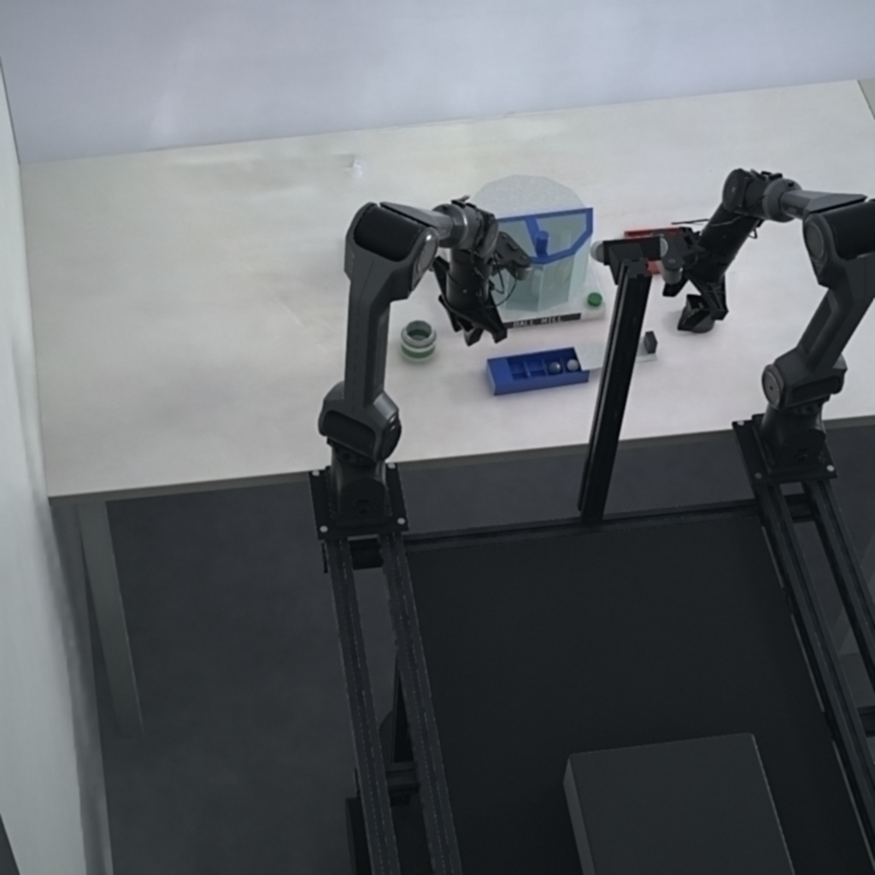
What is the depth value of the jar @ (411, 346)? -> About 8.5 feet from the camera.
